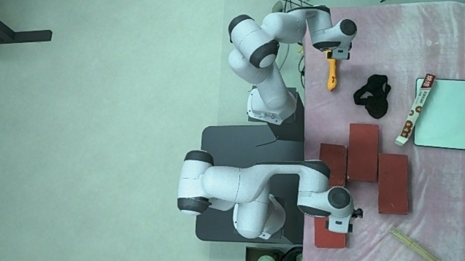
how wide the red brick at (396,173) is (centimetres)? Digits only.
12
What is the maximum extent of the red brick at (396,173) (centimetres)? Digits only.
24
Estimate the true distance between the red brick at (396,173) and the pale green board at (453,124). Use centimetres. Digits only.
33
